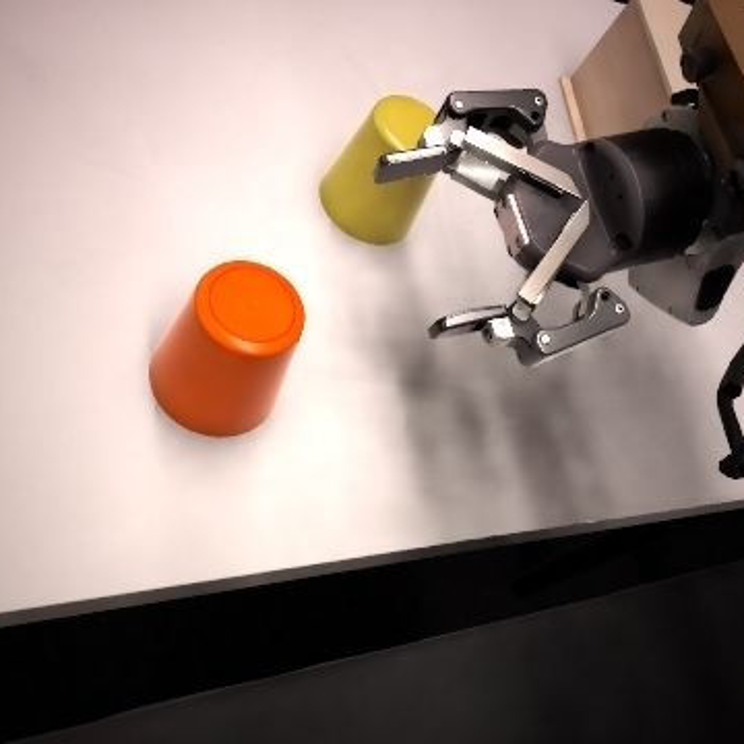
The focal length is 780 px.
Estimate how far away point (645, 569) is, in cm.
147.1
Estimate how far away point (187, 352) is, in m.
0.399
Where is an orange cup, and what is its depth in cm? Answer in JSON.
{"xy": [215, 366], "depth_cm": 39.4}
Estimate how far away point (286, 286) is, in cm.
41.1
